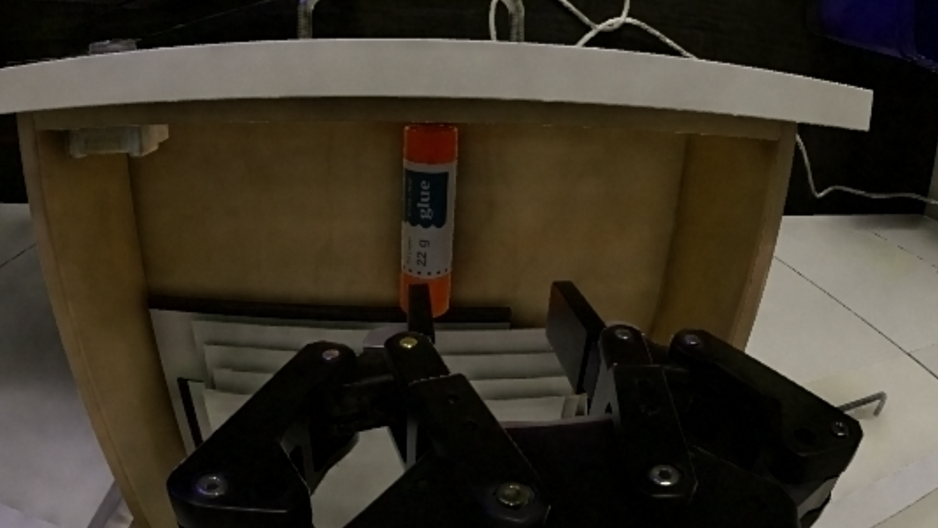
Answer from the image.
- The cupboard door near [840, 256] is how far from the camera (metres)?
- 0.673 m
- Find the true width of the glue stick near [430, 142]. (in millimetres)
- 26 mm
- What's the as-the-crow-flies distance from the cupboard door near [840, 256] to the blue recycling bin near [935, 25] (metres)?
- 0.591 m
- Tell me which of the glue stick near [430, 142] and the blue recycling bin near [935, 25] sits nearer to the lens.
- the glue stick
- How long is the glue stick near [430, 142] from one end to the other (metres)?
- 0.082 m
